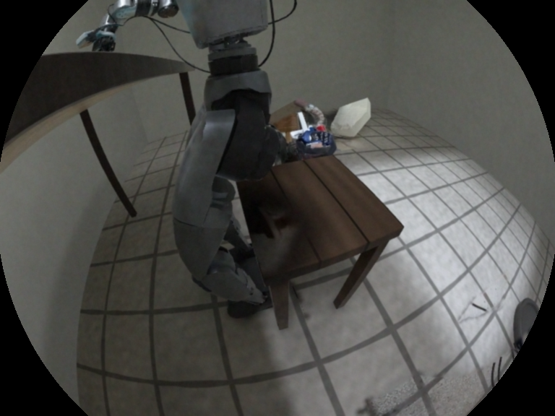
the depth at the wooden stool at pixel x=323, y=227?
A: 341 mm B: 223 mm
A
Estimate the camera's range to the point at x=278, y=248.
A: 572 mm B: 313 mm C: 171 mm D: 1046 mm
B
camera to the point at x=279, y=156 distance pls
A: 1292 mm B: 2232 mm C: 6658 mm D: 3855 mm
A
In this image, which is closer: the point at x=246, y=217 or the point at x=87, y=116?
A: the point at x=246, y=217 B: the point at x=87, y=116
A
